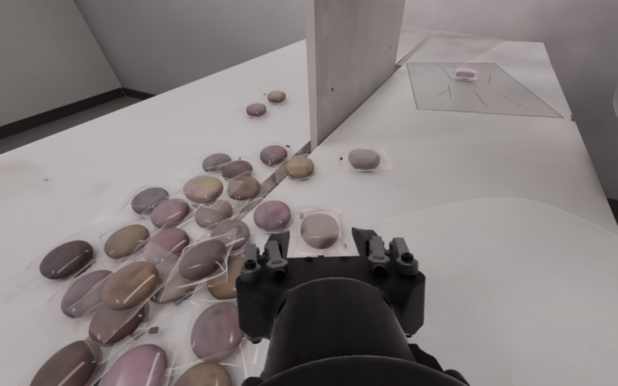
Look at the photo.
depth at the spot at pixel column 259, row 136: 467 millimetres.
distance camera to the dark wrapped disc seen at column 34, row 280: 244 millimetres.
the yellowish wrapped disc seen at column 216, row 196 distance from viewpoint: 296 millimetres.
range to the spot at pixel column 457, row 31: 1035 millimetres.
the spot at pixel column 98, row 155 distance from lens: 439 millimetres.
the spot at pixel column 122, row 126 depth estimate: 520 millimetres.
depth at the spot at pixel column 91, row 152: 446 millimetres.
